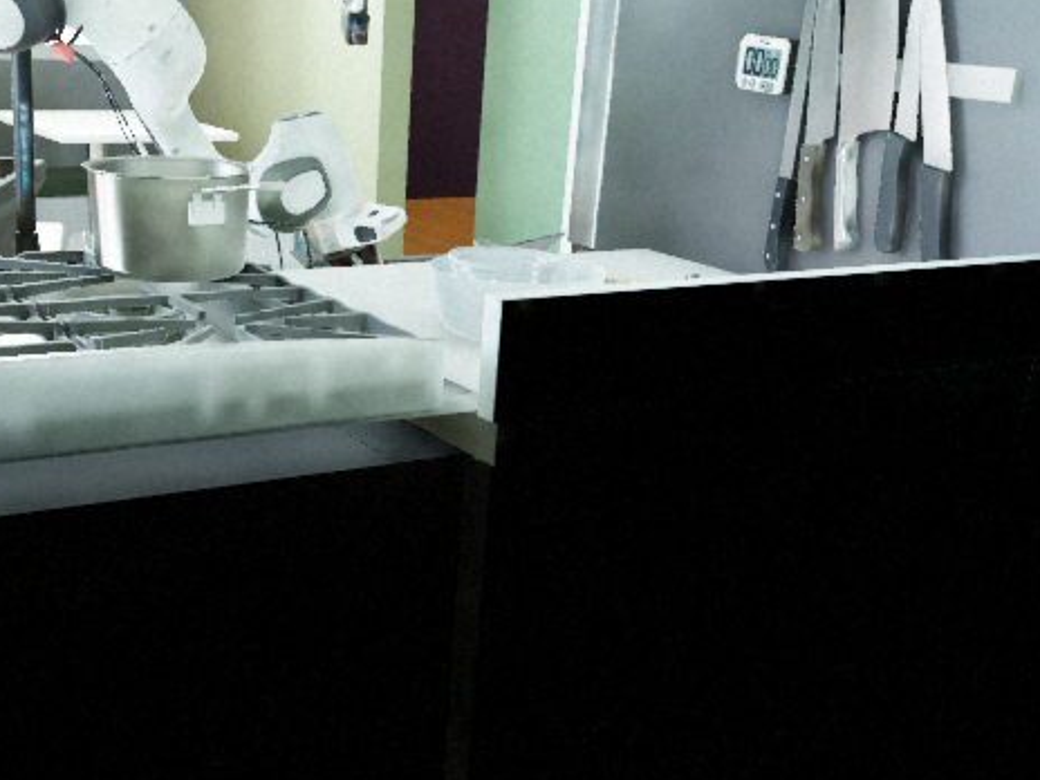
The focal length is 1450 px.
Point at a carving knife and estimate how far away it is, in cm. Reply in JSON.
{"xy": [902, 135], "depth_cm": 158.1}
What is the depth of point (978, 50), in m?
1.499
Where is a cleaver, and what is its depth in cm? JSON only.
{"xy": [873, 23], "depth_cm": 159.6}
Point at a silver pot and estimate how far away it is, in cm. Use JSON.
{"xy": [171, 202], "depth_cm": 138.7}
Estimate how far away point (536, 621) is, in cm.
128.3
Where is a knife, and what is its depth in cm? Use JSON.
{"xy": [940, 234], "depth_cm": 155.0}
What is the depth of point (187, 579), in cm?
112.2
